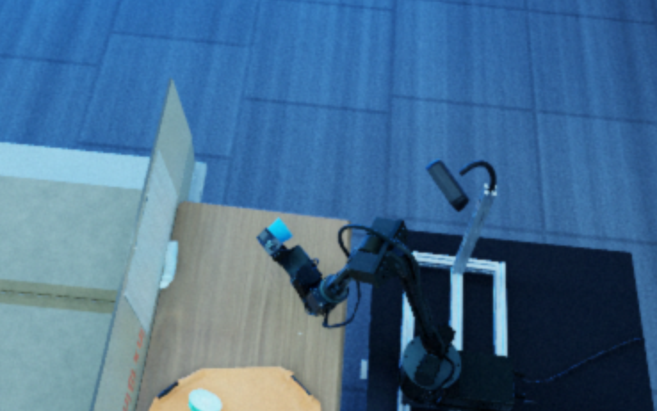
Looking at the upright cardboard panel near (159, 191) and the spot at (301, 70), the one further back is the spot at (301, 70).
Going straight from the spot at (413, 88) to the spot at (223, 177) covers 2.5 feet.
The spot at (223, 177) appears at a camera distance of 8.6 feet.
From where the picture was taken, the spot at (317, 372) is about 4.8 feet away.
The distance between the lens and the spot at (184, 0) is 10.0 feet.
